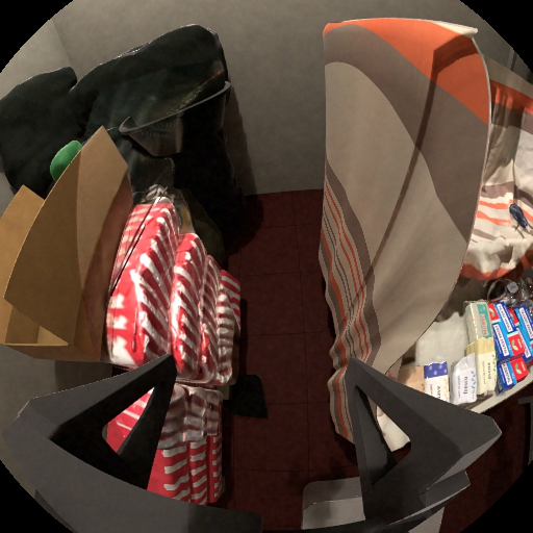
**Question:** Along the approach axis only, how far from the fingertips to the brown cardboard box at (x=49, y=300)?
**Answer:** Depth-wise, along the approach, the brown cardboard box at (x=49, y=300) lies in front of the fingers by 3.7 inches.

**Question:** For the next grasp on the brown cardboard box at (x=49, y=300), shift left or shift right?
**Answer:** For alignment with the brown cardboard box at (x=49, y=300), the direction of travel is left.

**Question:** How far does the hand have to reach forward to get level with the surface at (x=369, y=268)?
**Answer:** To be level with the surface at (x=369, y=268), the gripper must still advance 9.1 inches.

**Question:** distance gripper fingertips→the surface at (x=402, y=202)?
**Answer:** Measured at the fingertips, my distance to the surface at (x=402, y=202) is 8.2 inches.

**Question:** Wrist camera view: which way, up or down, to aim the gripper at the surface at (x=377, y=49)?
**Answer:** To be aimed dead at the surface at (x=377, y=49), I should move in my camera view up.

